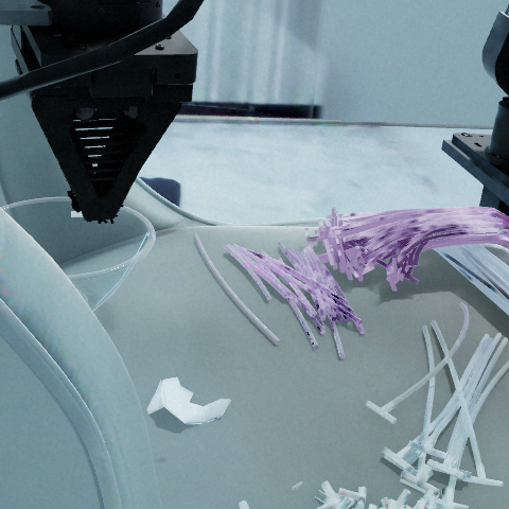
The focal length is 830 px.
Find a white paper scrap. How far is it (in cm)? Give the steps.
Location: (169, 397)
Opposite edges: (155, 393), (217, 418)
Apparent span = sqrt((217 - 155)**2 + (418 - 393)**2) = 67 px
Real span ~ 3.4 cm
Depth = focal length * real span / apparent span = 830 * 3.4 / 67 = 42.1 cm
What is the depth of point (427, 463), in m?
0.388
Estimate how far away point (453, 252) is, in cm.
60.1
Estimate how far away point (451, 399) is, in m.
0.434
